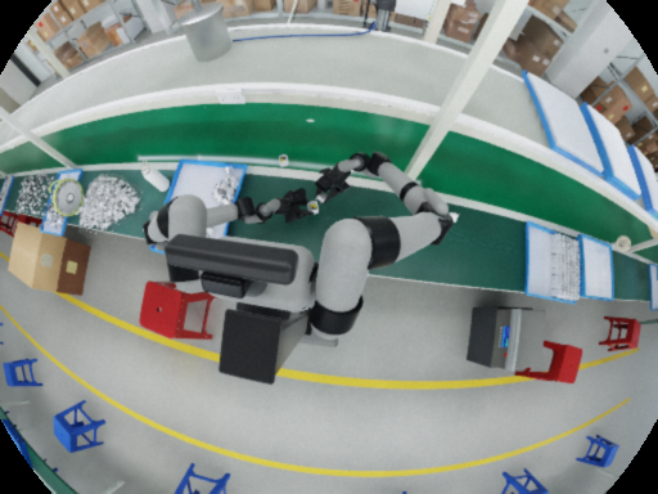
- I want to know how far the tray located at <540, 265> is from the camera. I need it in m.
- around 0.961 meters
- Estimate the distance from the camera to the red stool located at <162, 322>. I need it in m.
- around 1.150 meters
- Would you say the spot at <345, 31> is behind the flask located at <157, 178>, depth-wise, from the camera's view?
- no
- For this image, determine the depth of the spot at <521, 135>. I need it in m.
- around 0.604 meters
- Now determine: the spot at <454, 272> or the spot at <312, 389>, which is farther from the camera?
- the spot at <312, 389>
- What's the straight distance from the flask located at <157, 178> over to the tray located at <540, 265> in m?
- around 1.839 meters
- How far is the spot at <219, 333> located from the spot at <279, 452> in m?
- around 0.976 meters
